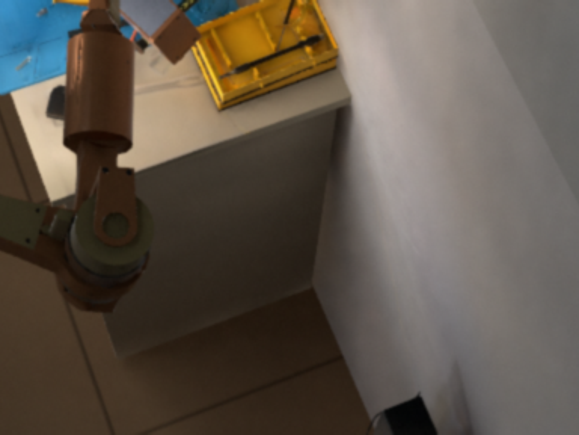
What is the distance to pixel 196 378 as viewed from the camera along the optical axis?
7.030 ft

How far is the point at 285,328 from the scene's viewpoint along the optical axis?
2.18 meters

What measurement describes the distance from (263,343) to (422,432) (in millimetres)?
709

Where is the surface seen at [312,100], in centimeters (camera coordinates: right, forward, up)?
(2.7, 150.1, 13.7)

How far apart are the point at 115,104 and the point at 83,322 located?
113.4 centimetres

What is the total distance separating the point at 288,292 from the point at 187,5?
81.0 centimetres

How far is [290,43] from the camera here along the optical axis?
1499mm

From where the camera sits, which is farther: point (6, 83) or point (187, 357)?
point (187, 357)

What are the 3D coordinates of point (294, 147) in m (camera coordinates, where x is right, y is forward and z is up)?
(0.007, 1.638, 0.089)

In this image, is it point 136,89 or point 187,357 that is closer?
point 136,89

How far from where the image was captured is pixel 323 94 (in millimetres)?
1504

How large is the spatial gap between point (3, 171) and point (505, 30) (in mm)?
1450

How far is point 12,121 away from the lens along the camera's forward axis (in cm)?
231.0

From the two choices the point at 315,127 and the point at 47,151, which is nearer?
the point at 47,151

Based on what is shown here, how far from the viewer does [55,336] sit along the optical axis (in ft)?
7.09

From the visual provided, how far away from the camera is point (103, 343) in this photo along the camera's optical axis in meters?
2.16

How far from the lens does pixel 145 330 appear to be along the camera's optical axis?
206.3 centimetres
